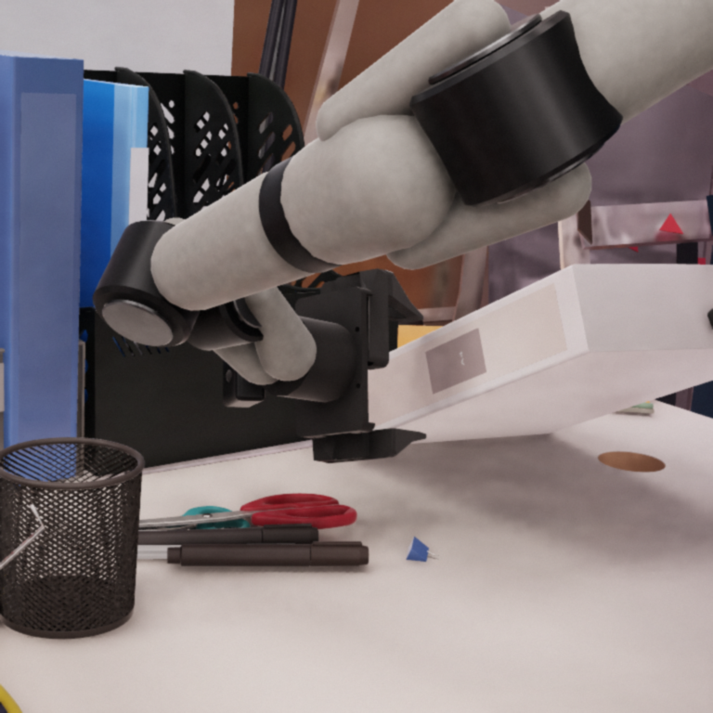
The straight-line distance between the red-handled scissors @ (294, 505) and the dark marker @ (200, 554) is 4.7 inches.
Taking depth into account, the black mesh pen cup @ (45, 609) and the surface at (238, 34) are 58.9 inches apart.
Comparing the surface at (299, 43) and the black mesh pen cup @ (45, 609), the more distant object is the surface at (299, 43).
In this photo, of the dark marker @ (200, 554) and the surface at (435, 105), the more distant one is the dark marker @ (200, 554).
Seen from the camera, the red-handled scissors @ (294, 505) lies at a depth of 39.2 inches.
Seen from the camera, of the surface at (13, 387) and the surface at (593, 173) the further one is the surface at (593, 173).
